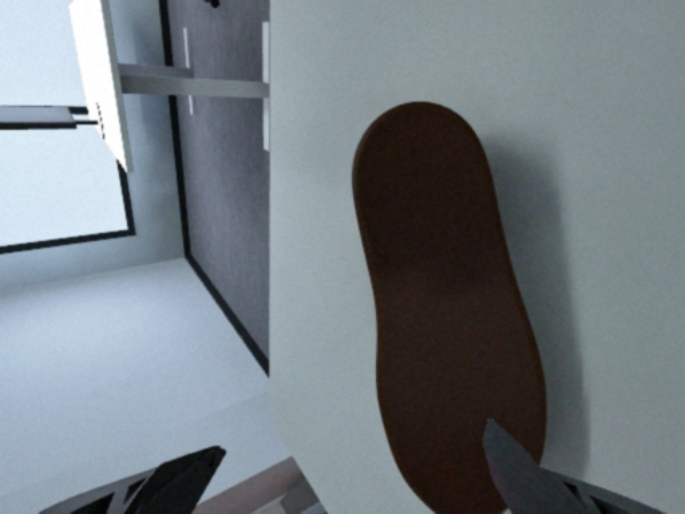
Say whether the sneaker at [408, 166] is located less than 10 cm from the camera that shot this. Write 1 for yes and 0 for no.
0
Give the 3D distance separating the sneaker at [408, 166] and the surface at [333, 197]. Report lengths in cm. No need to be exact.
That's roughly 17 cm.
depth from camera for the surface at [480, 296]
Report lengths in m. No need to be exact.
The surface at [480, 296] sits about 0.20 m away.
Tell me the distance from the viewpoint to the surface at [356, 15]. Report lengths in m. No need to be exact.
Depth: 0.29 m.
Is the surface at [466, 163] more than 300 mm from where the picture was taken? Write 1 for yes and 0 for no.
0
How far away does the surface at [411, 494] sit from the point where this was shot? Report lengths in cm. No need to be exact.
I'd estimate 35 cm.
